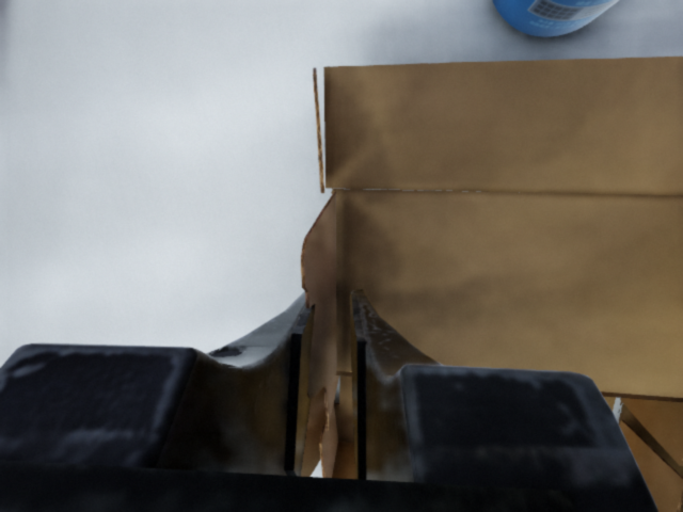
How far forward is the point at [488, 37], measured from the fingertips along where the gripper points, in millimetres?
=> 117
If I wanted my jaws lined up with the point at [228, 86], how far would I slide sideways, in millimetres? Use signs: + is right.
=> -68
what sideways move puts the gripper in line with the point at [488, 37], in millimetres? Positive means right.
=> 73
Is the point at [203, 309] within a radius of 200 millimeters around the gripper fingertips?
=> yep
I'd like the distance from the camera to the point at [228, 86]. Report lengths in millimetres.
=> 194
